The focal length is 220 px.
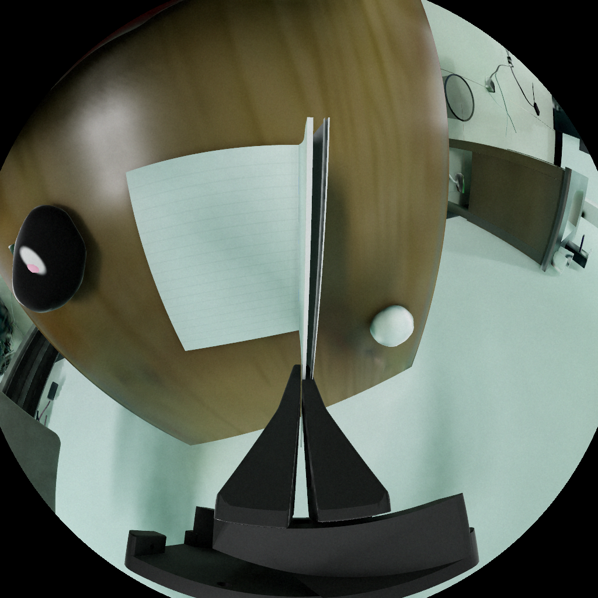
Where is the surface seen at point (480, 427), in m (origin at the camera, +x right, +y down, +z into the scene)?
(0.410, 0.291, 0.327)

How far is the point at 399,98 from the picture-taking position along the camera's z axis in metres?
0.146

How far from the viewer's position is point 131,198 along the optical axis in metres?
0.138

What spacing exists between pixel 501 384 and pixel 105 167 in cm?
80.1

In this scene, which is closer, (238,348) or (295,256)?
(295,256)

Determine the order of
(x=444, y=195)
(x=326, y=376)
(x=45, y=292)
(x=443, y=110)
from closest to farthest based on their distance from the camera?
(x=45, y=292) < (x=443, y=110) < (x=444, y=195) < (x=326, y=376)

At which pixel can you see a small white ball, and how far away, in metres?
[396, 324], 0.291 metres

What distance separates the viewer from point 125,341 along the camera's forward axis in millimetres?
218

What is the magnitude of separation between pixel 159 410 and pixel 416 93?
59.0cm

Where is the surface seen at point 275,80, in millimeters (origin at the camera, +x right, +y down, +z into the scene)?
(-19, -177, 119)

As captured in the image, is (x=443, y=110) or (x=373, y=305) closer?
(x=443, y=110)

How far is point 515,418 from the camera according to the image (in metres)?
0.299

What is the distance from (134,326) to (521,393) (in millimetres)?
803

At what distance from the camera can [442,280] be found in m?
0.698

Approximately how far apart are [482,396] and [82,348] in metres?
0.782

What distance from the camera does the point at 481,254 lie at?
759mm

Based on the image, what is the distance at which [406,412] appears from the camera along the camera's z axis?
0.418 m

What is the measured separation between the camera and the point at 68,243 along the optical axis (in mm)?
116
